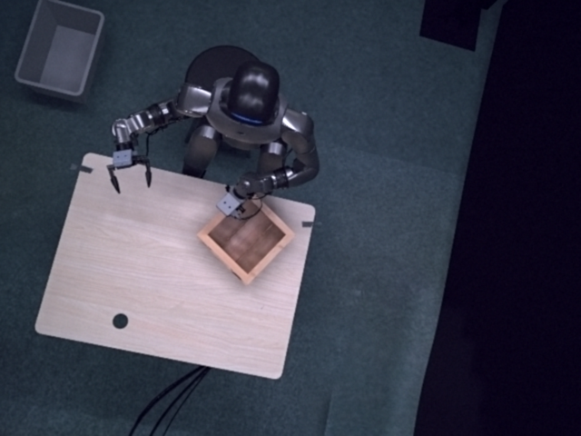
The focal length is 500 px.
[INFO] distance camera to the point at column 312, row 194: 2.43 m.
[INFO] the point at column 34, row 44 depth value: 2.19 m.
[INFO] depth of the point at column 300, row 426: 2.26 m.
[INFO] the point at column 301, row 421 z-depth: 2.26 m.
